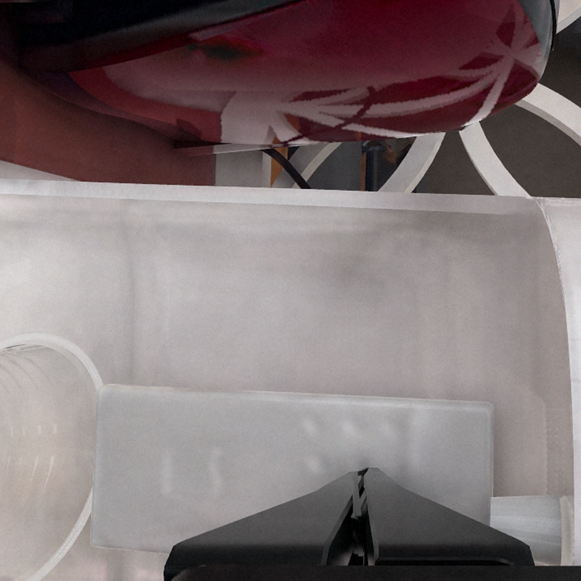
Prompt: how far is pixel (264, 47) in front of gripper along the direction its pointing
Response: 13.2 cm.

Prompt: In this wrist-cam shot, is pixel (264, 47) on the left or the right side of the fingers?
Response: Left.

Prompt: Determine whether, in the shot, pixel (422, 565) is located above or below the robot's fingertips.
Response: Below.

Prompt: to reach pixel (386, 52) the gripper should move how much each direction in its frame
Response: 0.5 cm right; 12.7 cm up; 13.1 cm forward.

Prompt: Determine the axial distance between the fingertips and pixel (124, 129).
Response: 26.6 cm.

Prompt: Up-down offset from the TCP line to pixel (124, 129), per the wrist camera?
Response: 10.2 cm up.

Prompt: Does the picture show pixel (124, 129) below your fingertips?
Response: No.

